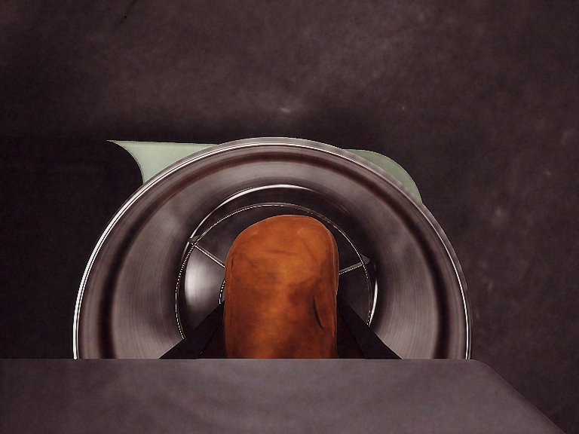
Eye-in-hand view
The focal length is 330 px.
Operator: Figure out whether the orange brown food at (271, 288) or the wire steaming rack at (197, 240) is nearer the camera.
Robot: orange brown food
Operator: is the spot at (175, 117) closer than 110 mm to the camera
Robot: No.
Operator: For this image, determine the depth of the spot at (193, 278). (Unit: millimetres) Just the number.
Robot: 211
